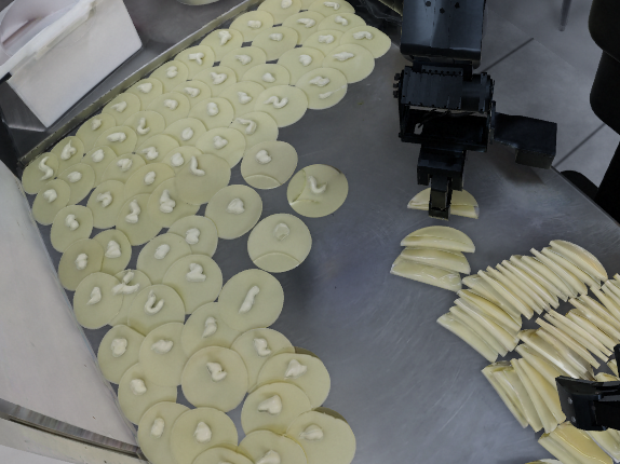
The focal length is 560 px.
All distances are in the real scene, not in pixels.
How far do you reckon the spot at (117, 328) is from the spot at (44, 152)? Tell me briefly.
Estimated: 0.404 m.

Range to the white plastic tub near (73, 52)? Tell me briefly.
The depth is 0.890 m.

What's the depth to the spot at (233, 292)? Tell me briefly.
Roughly 0.734 m from the viewpoint.

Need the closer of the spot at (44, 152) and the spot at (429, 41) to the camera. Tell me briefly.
Pretty sure it's the spot at (429, 41).

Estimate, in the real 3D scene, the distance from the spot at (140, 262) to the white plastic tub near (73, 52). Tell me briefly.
Just about 0.412 m.

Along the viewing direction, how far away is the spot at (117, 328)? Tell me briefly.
0.741 m.

